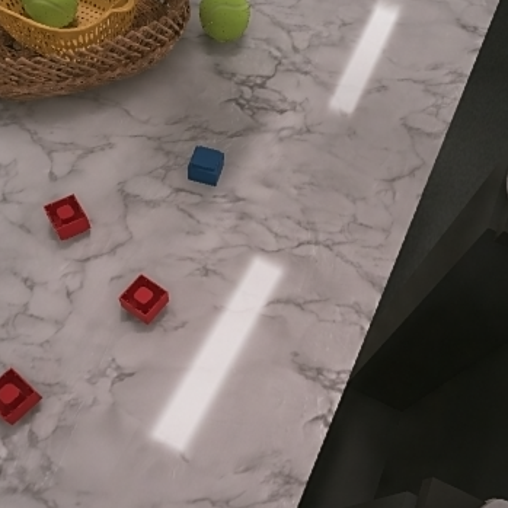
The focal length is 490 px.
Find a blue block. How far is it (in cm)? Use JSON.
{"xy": [208, 169], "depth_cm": 51.5}
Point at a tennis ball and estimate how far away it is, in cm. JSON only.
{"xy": [233, 16], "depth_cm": 58.7}
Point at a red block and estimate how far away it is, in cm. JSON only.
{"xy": [12, 403], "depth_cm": 40.1}
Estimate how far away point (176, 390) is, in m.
0.435
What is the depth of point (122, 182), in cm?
52.6
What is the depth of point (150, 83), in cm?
59.0
